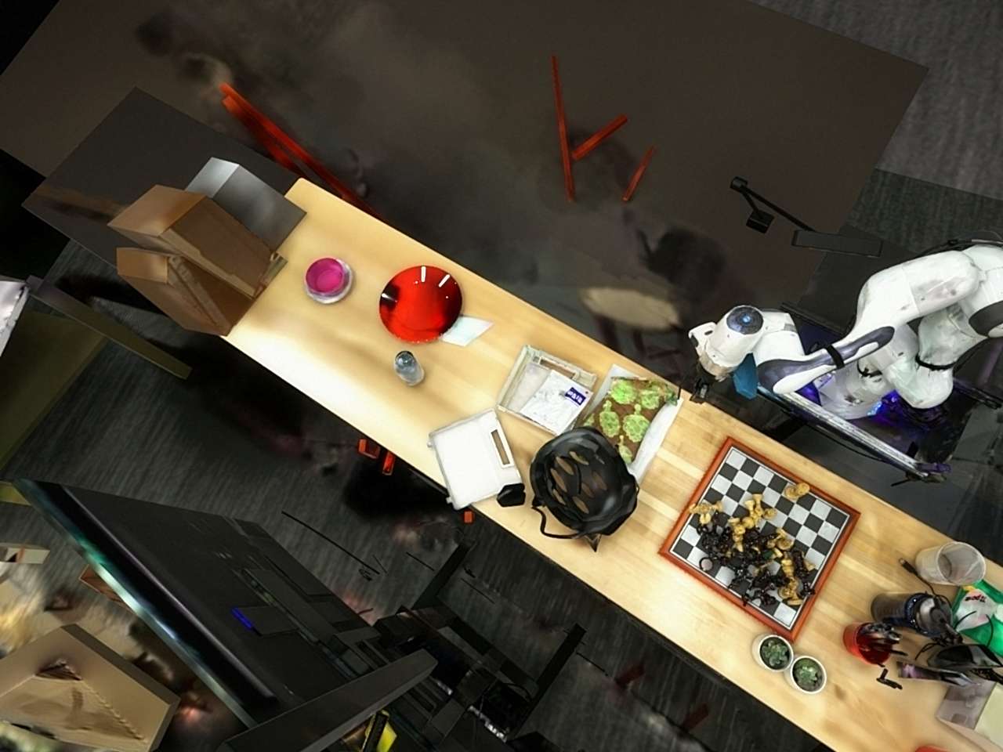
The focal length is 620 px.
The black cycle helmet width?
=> about 0.28 meters
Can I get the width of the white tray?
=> about 0.20 meters
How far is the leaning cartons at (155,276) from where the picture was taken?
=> about 1.63 meters
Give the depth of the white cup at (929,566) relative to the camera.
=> about 1.47 meters
